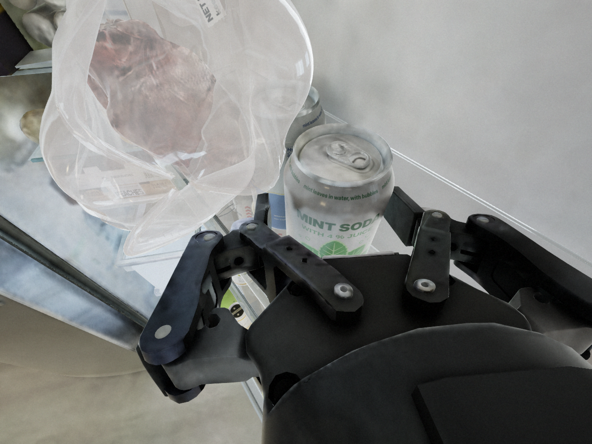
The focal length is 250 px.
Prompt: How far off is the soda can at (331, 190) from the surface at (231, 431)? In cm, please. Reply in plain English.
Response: I get 122.6 centimetres.

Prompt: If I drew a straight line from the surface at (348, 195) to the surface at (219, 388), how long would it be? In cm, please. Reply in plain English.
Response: About 123.9 centimetres.

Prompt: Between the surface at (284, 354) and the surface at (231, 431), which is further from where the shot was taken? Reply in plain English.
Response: I think the surface at (231, 431).

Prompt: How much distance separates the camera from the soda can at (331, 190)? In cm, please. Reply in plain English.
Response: It's about 12.7 centimetres away.

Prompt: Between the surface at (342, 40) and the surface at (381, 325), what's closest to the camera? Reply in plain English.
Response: It looks like the surface at (381, 325) is nearer.

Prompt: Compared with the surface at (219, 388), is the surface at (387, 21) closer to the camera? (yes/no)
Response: Yes

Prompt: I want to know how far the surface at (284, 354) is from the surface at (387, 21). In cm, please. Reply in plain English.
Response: About 17.2 centimetres.

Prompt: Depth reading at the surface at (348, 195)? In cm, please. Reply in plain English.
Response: Around 12.7 centimetres.

